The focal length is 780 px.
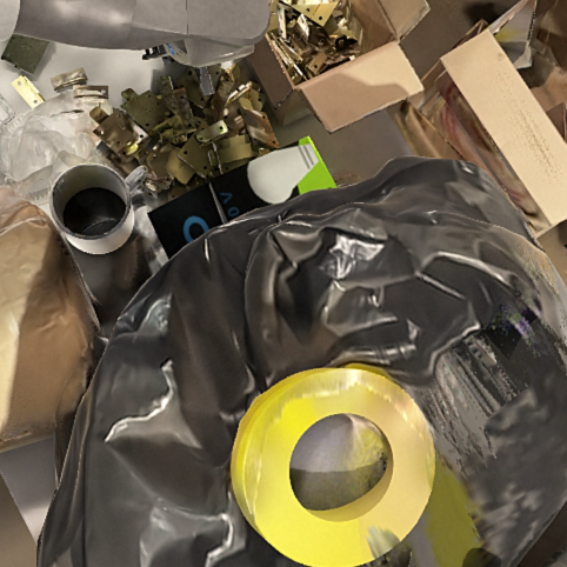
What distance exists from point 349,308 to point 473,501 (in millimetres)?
207

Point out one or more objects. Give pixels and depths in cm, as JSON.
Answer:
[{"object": "brass latch", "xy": [145, 107], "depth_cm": 88.9}, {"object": "yellow tape roll", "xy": [271, 485], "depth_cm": 55.1}]

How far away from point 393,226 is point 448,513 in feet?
0.826

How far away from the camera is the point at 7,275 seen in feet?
2.437

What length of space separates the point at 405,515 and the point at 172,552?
0.601 ft

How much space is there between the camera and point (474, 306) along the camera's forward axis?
0.585 meters

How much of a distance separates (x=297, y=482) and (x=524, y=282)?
0.234m

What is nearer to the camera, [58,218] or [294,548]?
[294,548]

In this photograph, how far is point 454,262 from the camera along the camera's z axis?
0.592 meters

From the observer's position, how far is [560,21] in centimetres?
161.4

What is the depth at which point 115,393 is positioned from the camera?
0.645 m

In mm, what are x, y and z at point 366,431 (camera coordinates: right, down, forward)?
(61, 109, 572)

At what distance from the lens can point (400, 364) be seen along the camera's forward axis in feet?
1.982

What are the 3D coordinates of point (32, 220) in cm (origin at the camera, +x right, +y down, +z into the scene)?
(-24.5, -6.1, 76.8)

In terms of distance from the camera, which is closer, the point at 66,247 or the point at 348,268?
the point at 348,268

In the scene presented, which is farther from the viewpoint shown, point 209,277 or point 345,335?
point 209,277

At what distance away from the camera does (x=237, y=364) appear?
66.9cm

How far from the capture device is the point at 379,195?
2.329 feet
